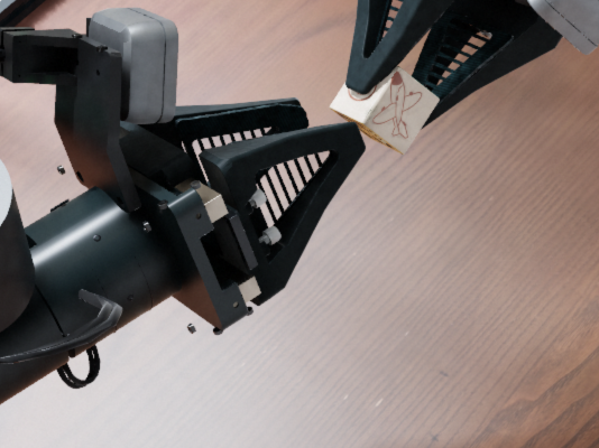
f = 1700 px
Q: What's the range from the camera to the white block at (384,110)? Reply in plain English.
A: Depth: 74.8 cm.
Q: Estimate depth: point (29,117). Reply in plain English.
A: 100.1 cm, roughly.
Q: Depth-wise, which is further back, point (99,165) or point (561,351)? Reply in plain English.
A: Point (561,351), I'd say.
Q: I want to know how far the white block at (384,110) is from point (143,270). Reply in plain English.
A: ~13.3 cm
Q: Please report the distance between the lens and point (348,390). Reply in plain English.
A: Roughly 89.0 cm from the viewpoint.
